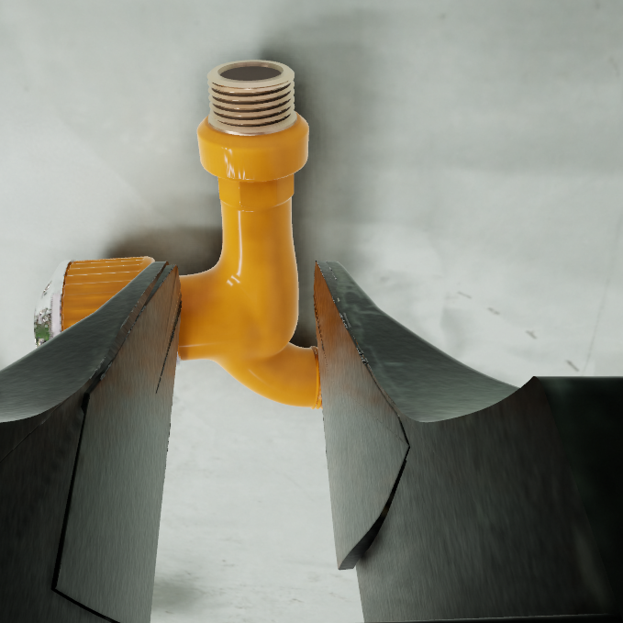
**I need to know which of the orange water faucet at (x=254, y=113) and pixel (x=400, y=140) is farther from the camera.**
pixel (x=400, y=140)

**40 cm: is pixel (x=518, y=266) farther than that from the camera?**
No.

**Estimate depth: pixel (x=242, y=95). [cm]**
14

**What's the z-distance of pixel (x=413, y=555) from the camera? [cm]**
7

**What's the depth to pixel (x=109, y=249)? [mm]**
189

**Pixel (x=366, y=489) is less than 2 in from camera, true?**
No.

